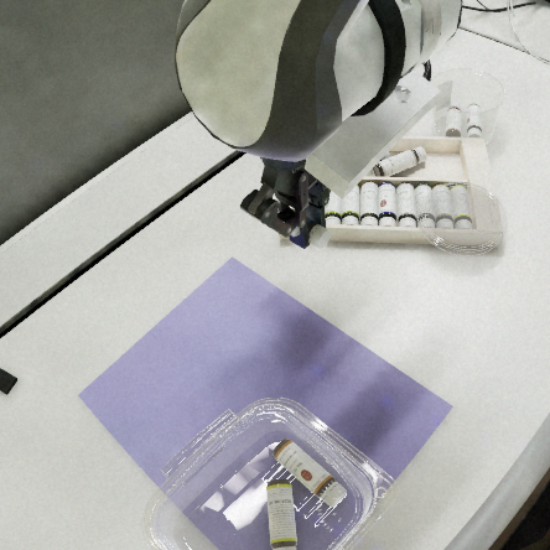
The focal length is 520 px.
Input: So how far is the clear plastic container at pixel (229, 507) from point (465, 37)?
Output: 94.2 centimeters
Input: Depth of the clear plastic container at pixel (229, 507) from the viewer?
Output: 41.7 centimeters
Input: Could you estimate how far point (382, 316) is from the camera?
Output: 58.7 centimeters
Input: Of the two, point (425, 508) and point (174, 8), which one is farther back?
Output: Point (174, 8)
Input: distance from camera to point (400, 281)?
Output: 61.1 centimeters
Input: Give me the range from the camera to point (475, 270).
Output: 60.5 centimeters
